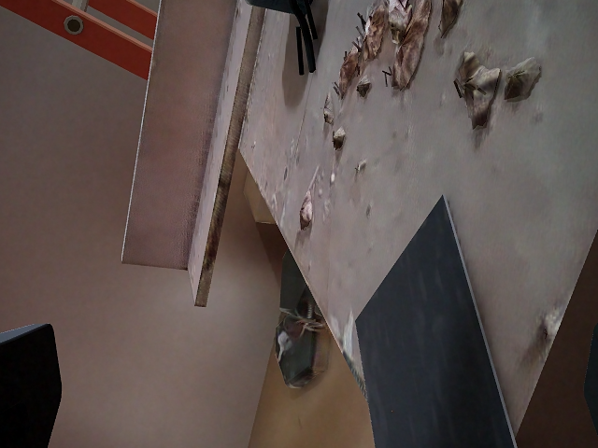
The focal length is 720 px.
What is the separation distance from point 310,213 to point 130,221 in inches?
15.12

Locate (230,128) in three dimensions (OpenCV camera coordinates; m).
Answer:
(-0.063, -0.088, 0.657)

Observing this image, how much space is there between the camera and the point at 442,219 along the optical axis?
0.266 metres

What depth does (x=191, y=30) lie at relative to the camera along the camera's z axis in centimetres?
69.9

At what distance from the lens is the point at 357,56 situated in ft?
1.243

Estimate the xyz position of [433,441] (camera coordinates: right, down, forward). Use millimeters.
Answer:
(47, 77, 253)

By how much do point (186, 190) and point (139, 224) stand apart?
0.062 meters

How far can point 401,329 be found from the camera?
11.33 inches

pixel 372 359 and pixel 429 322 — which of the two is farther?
pixel 372 359

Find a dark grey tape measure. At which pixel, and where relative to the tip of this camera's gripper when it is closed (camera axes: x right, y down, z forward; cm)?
[304, 9], offset (-0.1, -16.8, 36.6)

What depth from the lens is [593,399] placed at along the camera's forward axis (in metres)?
0.119

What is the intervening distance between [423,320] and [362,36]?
16.9 centimetres

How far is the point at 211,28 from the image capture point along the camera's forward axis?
70.3 cm

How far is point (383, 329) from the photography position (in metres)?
0.304

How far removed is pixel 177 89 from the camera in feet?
2.355

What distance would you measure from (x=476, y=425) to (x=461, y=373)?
0.062ft

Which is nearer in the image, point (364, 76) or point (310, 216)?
point (364, 76)

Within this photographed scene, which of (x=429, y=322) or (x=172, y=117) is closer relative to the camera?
(x=429, y=322)

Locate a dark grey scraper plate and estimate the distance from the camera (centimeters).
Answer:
[433,394], 25.7 centimeters
